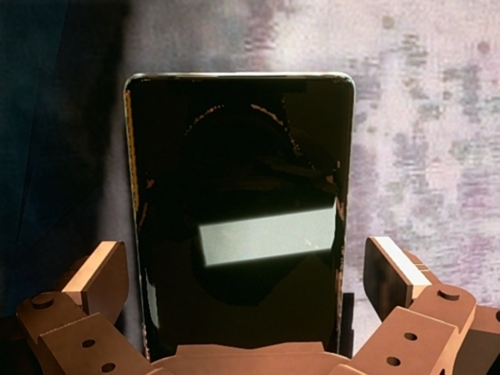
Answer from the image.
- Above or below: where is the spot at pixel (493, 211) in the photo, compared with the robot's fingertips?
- Above.
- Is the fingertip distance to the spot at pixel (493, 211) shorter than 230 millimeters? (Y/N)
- Y.
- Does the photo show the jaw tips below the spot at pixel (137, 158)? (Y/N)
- Y.
